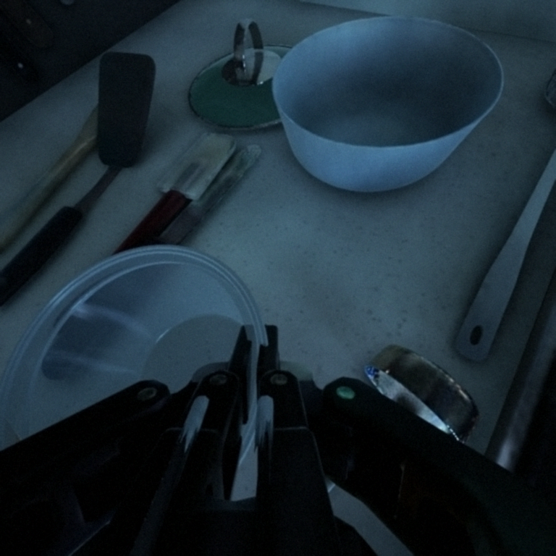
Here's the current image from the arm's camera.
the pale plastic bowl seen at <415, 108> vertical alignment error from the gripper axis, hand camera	Up by 16.3 centimetres
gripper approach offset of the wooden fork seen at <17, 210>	17.9 centimetres
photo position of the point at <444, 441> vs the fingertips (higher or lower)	Lower
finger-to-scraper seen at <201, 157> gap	23.7 centimetres
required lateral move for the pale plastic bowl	Right
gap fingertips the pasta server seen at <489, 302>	17.1 centimetres
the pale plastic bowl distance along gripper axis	20.5 centimetres
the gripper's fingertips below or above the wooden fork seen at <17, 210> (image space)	Below
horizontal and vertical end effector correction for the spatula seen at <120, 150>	Left by 17.4 centimetres, up by 12.5 centimetres
